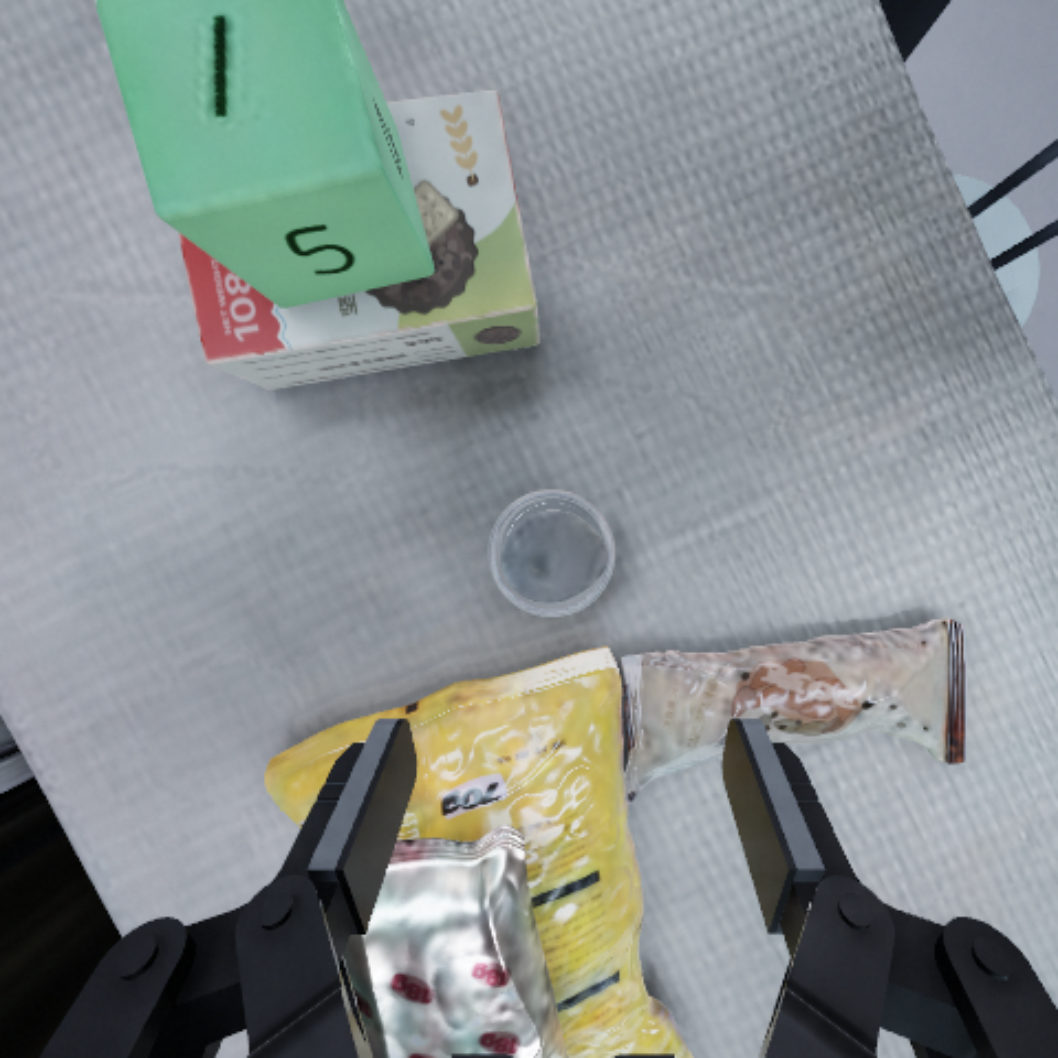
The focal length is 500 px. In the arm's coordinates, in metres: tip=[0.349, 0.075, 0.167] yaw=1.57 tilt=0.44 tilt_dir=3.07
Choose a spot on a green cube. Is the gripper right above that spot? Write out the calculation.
Green cube: at (283, 212)
Spot straight below the gripper: (565, 617)
Offset right in the picture ≈ -0.092 m
Offset up in the picture ≈ 0.156 m
Picture right, in the arm's axes = (cos(yaw), sin(yaw)) = (cos(1.57), sin(1.57)) = (0.001, 1.000)
Picture up, in the arm's axes = (-sin(yaw), cos(yaw)) = (-1.000, 0.001)
Move = offset right · picture right + offset up · picture up = -0.092 · (0.001, 1.000) + 0.156 · (-1.000, 0.001) = (-0.156, -0.092) m
New position = tip + move = (0.349, 0.075) + (-0.156, -0.092) = (0.193, -0.017) m
Length of the move = √((-0.156)² + (-0.092)²) = 0.181 m
Lined up (within 0.02 m)? 0.181 ≥ 0.02, so no
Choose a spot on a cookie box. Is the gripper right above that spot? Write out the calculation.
Cookie box: at (468, 225)
Spot straight below the gripper: (565, 617)
Offset right in the picture ≈ -0.043 m
Offset up in the picture ≈ 0.187 m
Picture right, in the arm's axes = (cos(yaw), sin(yaw)) = (cos(1.57), sin(1.57)) = (0.001, 1.000)
Picture up, in the arm's axes = (-sin(yaw), cos(yaw)) = (-1.000, 0.001)
Move = offset right · picture right + offset up · picture up = -0.043 · (0.001, 1.000) + 0.187 · (-1.000, 0.001) = (-0.187, -0.043) m
New position = tip + move = (0.349, 0.075) + (-0.187, -0.043) = (0.162, 0.032) m
Length of the move = √((-0.187)² + (-0.043)²) = 0.192 m
Lined up (within 0.02 m)? 0.192 ≥ 0.02, so no
